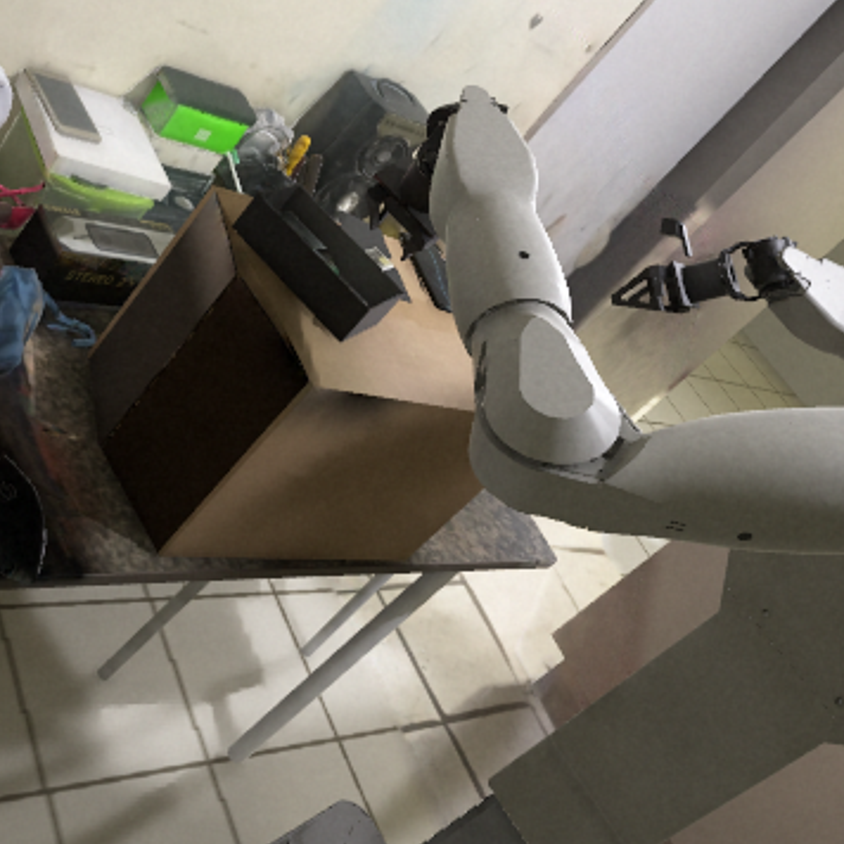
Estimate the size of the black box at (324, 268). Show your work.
Real size ≈ 19.4 cm
Edge pixels: (256, 196), (376, 322)
Size in the image = √((376 - 256)² + (322 - 196)²) = 174 px
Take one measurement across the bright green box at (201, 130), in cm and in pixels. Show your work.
Real size ≈ 15.7 cm
Edge pixels: (145, 101), (234, 147)
Size in the image = √((234 - 145)² + (147 - 101)²) = 100 px
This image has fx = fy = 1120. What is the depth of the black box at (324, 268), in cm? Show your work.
Distance from the camera = focal length · real size / size in the image = 1120 · 19.4 / 174 = 124.9 cm
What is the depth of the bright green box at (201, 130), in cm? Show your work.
Distance from the camera = focal length · real size / size in the image = 1120 · 15.7 / 100 = 175.8 cm
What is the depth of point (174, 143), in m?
1.693
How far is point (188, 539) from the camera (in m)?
1.268
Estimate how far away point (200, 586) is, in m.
1.938
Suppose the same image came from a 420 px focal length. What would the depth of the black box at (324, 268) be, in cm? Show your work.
Distance from the camera = focal length · real size / size in the image = 420 · 19.4 / 174 = 46.8 cm
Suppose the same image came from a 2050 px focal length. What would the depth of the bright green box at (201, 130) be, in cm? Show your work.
Distance from the camera = focal length · real size / size in the image = 2050 · 15.7 / 100 = 321.9 cm
